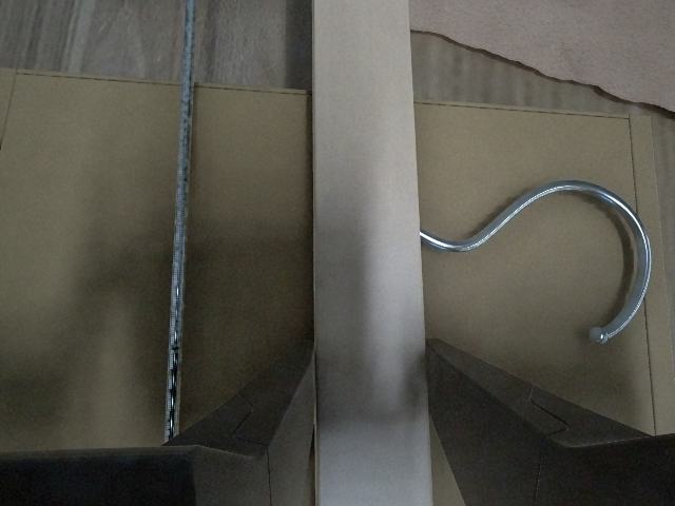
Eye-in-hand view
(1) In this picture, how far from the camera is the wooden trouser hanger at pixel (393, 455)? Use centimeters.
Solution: 9.5cm
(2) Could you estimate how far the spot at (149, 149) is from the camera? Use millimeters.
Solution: 119mm
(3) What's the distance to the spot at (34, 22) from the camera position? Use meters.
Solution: 0.192m
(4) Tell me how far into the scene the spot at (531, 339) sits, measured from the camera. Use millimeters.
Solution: 115mm
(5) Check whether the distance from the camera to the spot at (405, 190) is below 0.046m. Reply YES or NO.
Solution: NO
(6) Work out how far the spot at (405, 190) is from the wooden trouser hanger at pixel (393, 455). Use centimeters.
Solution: 6.7cm
